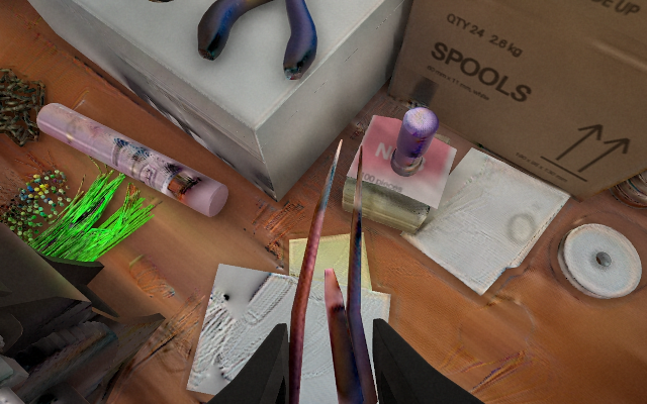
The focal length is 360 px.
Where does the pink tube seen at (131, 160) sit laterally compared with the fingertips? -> 14.8 centimeters left, more or less.
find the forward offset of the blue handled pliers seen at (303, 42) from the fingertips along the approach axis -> Something like 13.8 centimeters.
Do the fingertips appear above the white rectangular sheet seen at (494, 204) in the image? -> No.
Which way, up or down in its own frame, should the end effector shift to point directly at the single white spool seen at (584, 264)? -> It's down.
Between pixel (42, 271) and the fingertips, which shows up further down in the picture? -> In the picture, the fingertips appear further down.
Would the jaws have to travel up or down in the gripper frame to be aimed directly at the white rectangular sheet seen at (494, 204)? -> Move down.
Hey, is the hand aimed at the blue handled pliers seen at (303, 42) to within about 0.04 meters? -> no
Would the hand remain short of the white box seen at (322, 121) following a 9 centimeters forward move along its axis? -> yes
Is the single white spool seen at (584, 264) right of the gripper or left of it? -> From what I can see, right.
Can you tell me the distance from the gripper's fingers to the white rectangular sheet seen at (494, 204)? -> 23.9 centimeters away.
